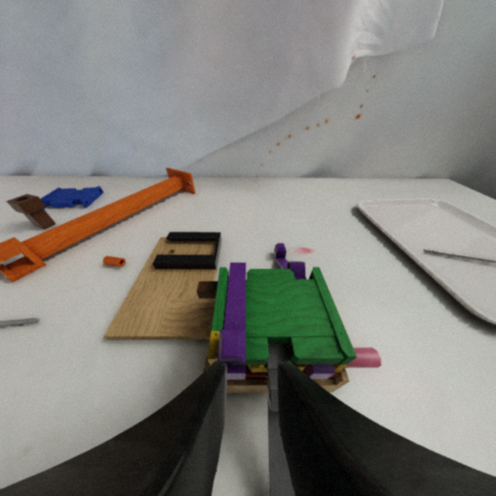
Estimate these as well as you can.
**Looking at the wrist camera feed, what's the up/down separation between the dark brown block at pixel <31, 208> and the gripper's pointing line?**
Up 0.139 m

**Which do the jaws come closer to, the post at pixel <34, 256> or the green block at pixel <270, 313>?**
The green block

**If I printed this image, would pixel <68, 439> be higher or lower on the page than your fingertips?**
Lower

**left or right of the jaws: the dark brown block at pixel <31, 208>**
Left

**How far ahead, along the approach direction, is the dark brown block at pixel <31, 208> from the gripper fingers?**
~0.176 m

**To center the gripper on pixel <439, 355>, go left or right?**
Right

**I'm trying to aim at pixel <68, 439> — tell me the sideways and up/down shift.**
Left 0.122 m and down 0.064 m

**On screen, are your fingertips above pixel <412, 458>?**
Yes

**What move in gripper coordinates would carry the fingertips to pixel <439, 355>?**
Right 0.171 m, down 0.028 m and forward 0.085 m

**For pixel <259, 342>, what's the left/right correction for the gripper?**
Right 0.005 m

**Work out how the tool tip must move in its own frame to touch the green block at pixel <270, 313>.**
Right 0.013 m, up 0.020 m and forward 0.039 m

